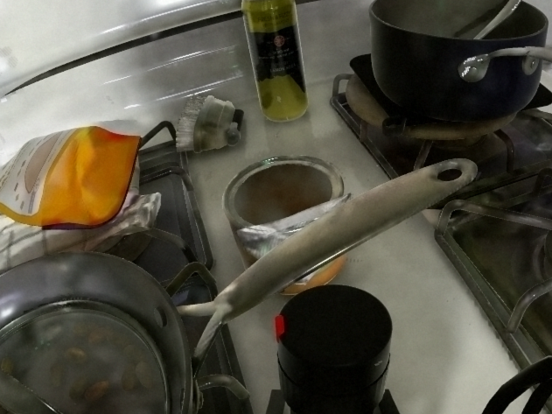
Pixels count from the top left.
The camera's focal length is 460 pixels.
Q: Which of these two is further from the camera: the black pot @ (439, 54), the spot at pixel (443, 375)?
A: the black pot @ (439, 54)
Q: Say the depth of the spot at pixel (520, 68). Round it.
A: 0.32m
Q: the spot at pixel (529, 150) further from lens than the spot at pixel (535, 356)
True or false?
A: true
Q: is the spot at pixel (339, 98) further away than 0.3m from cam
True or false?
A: true
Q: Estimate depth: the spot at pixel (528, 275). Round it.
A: 0.32m
